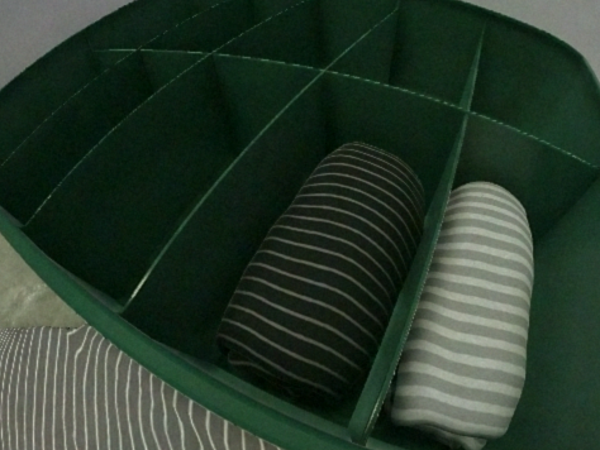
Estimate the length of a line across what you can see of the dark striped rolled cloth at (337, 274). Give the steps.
Physical span ≈ 5.0 cm
Edge pixels: (264, 238), (394, 303)
Apparent span = √((394 - 264)² + (303 - 238)²) = 145 px
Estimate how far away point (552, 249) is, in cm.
12.8
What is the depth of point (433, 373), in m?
0.083
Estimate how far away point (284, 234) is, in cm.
10.8
